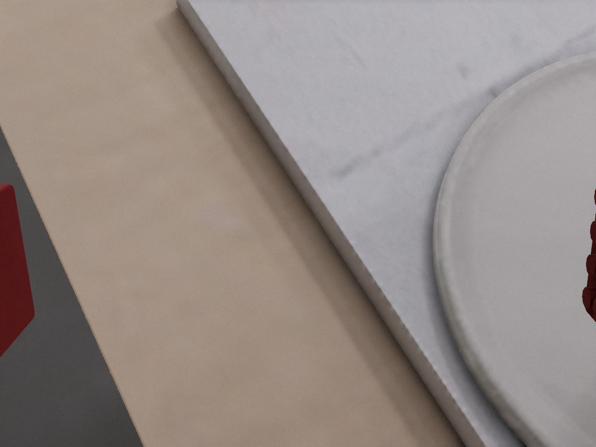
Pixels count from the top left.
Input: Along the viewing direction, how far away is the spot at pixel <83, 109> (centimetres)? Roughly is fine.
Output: It's roughly 32 cm from the lens.
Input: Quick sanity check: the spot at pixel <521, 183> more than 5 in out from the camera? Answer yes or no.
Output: Yes
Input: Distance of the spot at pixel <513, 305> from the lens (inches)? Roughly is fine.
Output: 10 in from the camera.
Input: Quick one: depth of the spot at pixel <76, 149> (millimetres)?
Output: That's 314 mm.
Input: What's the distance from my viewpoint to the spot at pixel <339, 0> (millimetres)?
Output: Its depth is about 333 mm.
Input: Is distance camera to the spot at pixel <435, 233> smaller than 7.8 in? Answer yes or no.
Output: No
